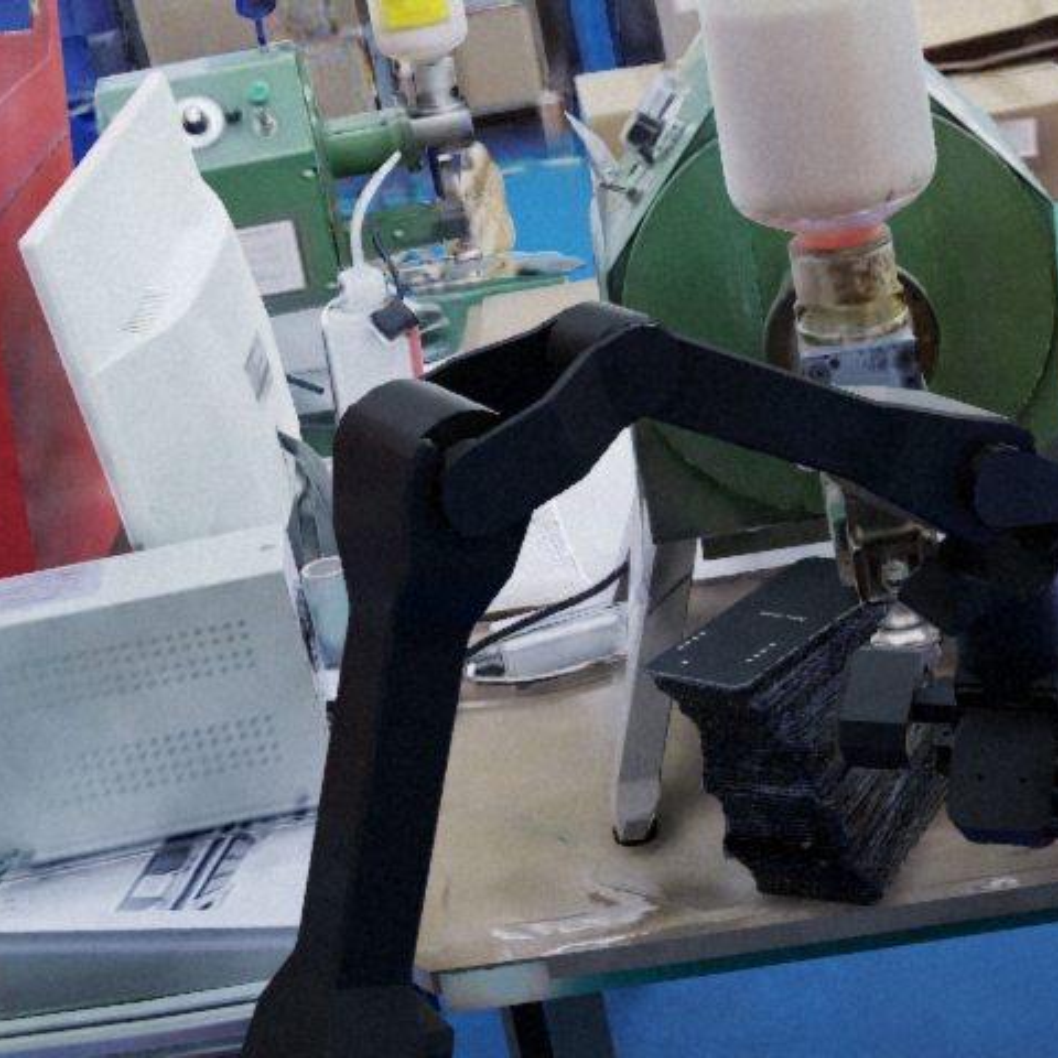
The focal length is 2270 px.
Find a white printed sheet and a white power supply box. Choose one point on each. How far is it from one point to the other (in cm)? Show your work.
White printed sheet: at (67, 900), depth ≈ 128.9 cm
White power supply box: at (89, 770), depth ≈ 129.7 cm
Difference across the image ≈ 7.4 cm
Depth difference = 129.7 − 128.9 = 0.8 cm
Total distance = √(difference across the image² + depth difference²) = √(7.4² + 0.8²) = 7.4 cm
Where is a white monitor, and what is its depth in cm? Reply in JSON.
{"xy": [115, 270], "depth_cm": 138.1}
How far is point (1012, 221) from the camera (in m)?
1.247
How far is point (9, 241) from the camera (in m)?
1.500
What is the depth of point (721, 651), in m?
1.194
